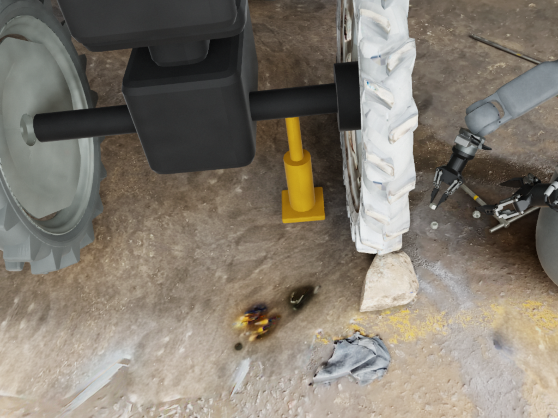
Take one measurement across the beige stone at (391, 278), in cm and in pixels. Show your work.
Real size ≈ 15.0 cm
Opposite edges: (362, 284), (415, 275)
Size in the image = √((415 - 362)² + (284 - 275)²) = 54 px
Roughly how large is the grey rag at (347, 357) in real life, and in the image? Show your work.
Real size ≈ 16.7 cm
Opposite edges: (325, 358), (389, 356)
Size in the image = √((389 - 325)² + (358 - 356)²) = 64 px
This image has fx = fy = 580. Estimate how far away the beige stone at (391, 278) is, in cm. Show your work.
Depth = focal length × real size / size in the image = 580 × 15.0 / 54 = 161.1 cm
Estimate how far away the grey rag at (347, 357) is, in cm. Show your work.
Depth = focal length × real size / size in the image = 580 × 16.7 / 64 = 151.3 cm
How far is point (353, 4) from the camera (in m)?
1.286
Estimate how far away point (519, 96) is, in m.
1.617
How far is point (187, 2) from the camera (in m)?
1.204
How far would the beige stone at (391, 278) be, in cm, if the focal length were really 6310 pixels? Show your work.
Depth = focal length × real size / size in the image = 6310 × 15.0 / 54 = 1752.8 cm
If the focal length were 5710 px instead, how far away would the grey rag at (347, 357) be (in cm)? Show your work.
Depth = focal length × real size / size in the image = 5710 × 16.7 / 64 = 1490.0 cm
